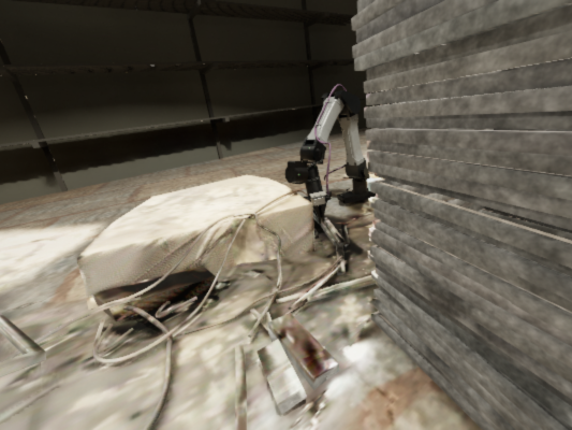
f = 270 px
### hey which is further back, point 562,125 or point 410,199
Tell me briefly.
That's point 410,199.

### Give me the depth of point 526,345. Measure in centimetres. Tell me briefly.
Estimated at 26.4cm.

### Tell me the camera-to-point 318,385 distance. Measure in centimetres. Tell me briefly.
Estimated at 43.2cm.

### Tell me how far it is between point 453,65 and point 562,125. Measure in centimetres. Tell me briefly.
I'd say 11.3cm.

